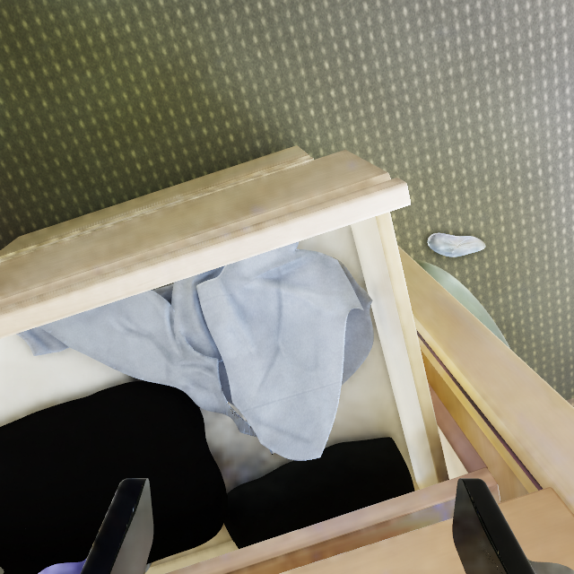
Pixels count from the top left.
How far off is pixel x=209, y=336 from whoever took this picture? Answer: 0.552 m
Find the depth of pixel x=553, y=111. Answer: 1.141 m
Where along the depth axis is pixel x=184, y=349, counting from the camera? Answer: 0.555 m
How far away does pixel x=281, y=294 sit from the point where this was shot? Answer: 0.532 m
In terms of depth, which comes first from the camera: pixel x=404, y=126 or pixel x=538, y=370? Answer: pixel x=404, y=126
